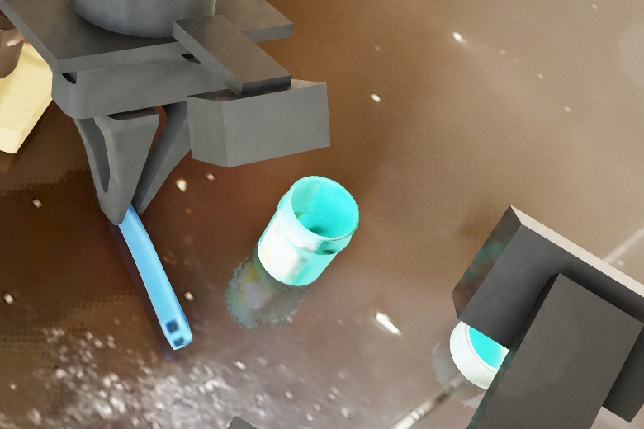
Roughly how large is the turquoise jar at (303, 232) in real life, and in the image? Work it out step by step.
Physical span ≈ 5.1 cm
Edge pixels: (268, 272), (344, 188)
Span in the image = √((344 - 268)² + (272 - 188)²) = 113 px
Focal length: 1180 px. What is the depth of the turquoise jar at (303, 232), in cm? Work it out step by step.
Distance = focal length × physical span / span in the image = 1180 × 5.1 / 113 = 53.3 cm
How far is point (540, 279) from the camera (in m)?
0.244
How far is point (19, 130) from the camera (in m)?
0.516
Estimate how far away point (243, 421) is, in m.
0.243
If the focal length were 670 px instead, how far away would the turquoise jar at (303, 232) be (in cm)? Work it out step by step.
Distance = focal length × physical span / span in the image = 670 × 5.1 / 113 = 30.2 cm
